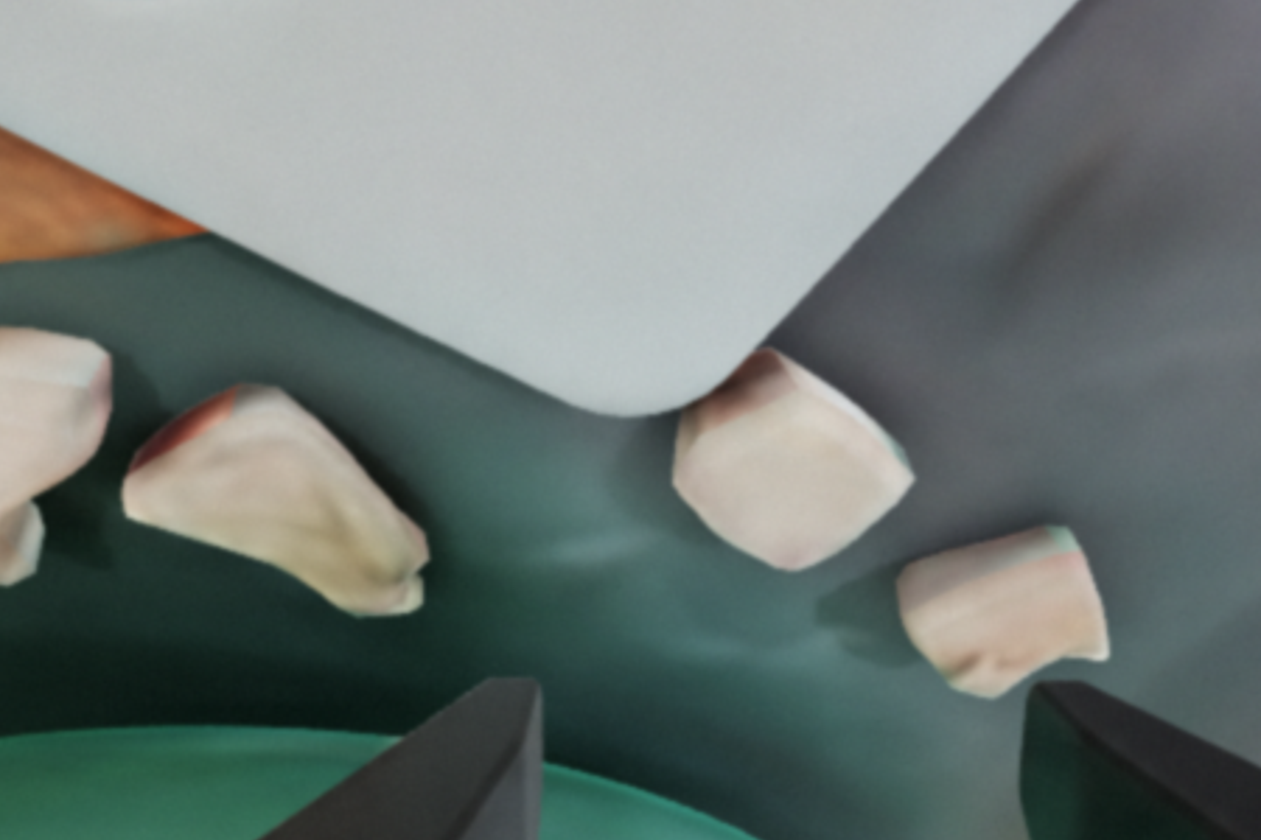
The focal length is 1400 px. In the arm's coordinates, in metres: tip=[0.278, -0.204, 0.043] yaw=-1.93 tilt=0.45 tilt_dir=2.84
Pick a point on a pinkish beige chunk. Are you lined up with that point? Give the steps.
Pinkish beige chunk: pixel (1001, 597)
Spot straight below the gripper: (740, 340)
Offset right in the image ≈ 0.035 m
Offset up in the image ≈ -0.039 m
Image right, in the arm's axes = (cos(yaw), sin(yaw)) = (cos(-1.93), sin(-1.93)) = (-0.352, -0.936)
Image up, in the arm's axes = (-sin(yaw), cos(yaw)) = (0.936, -0.352)
Move = offset right × image right + offset up × image up = 0.035 × (-0.352, -0.936) + (-0.039) × (0.936, -0.352) = (-0.049, -0.019) m
Target = tip + move = (0.278, -0.204) + (-0.049, -0.019) = (0.229, -0.223) m
Distance to move = √((-0.049)² + (-0.019)²) = 0.053 m
Lined up (within 0.02 m)? 0.053 ≥ 0.02, so no
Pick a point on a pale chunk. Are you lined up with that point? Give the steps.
Pale chunk: pixel (802, 449)
Spot straight below the gripper: (740, 340)
Offset right in the image ≈ 0.007 m
Offset up in the image ≈ -0.013 m
Image right, in the arm's axes = (cos(yaw), sin(yaw)) = (cos(-1.93), sin(-1.93)) = (-0.352, -0.936)
Image up, in the arm's axes = (-sin(yaw), cos(yaw)) = (0.936, -0.352)
Move = offset right × image right + offset up × image up = 0.007 × (-0.352, -0.936) + (-0.013) × (0.936, -0.352) = (-0.015, -0.002) m
Target = tip + move = (0.278, -0.204) + (-0.015, -0.002) = (0.263, -0.206) m
Distance to move = √((-0.015)² + (-0.002)²) = 0.015 m
Lined up (within 0.02 m)? 0.015 < 0.02, so yes
